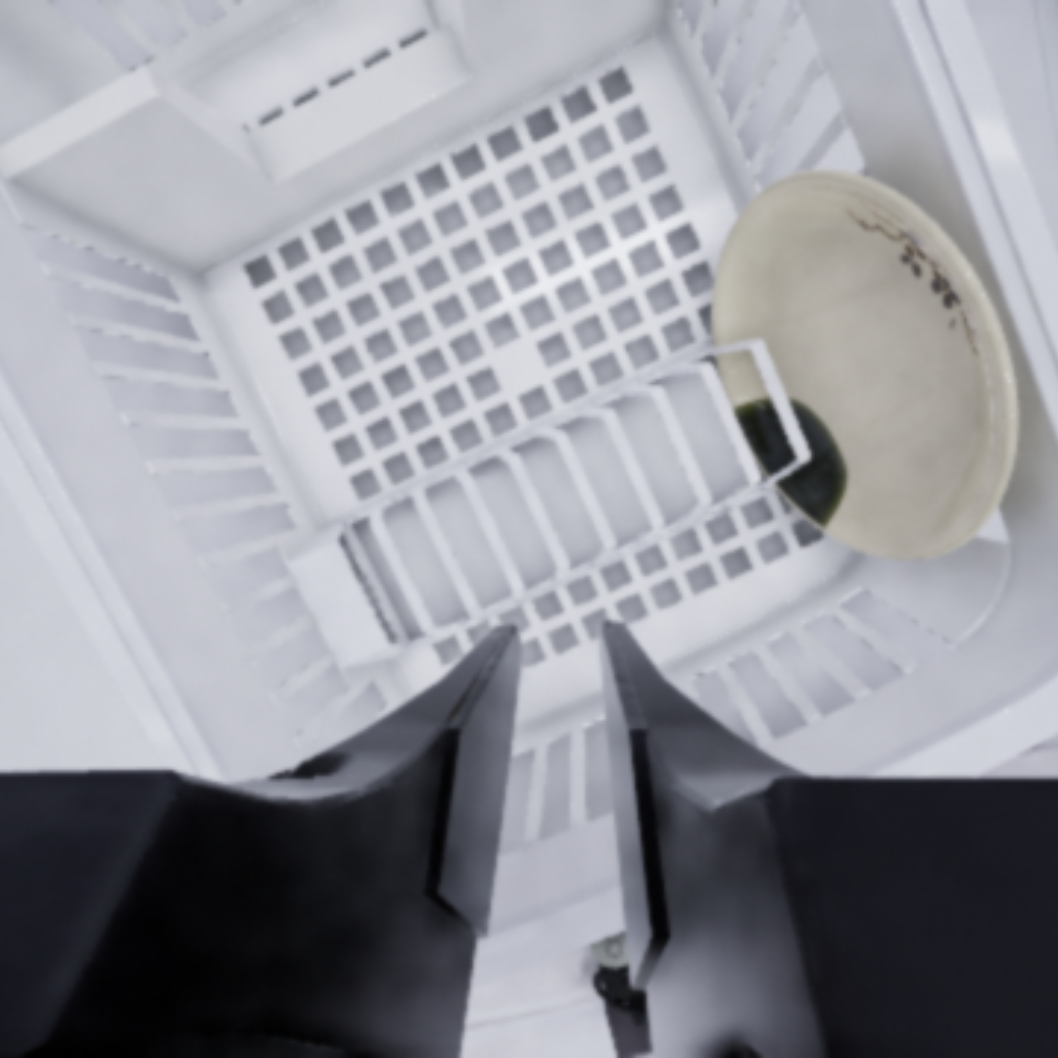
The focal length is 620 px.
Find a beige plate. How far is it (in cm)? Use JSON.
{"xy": [868, 401], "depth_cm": 24.5}
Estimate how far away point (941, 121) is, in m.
0.17
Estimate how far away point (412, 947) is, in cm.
7.4
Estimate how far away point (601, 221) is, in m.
0.31
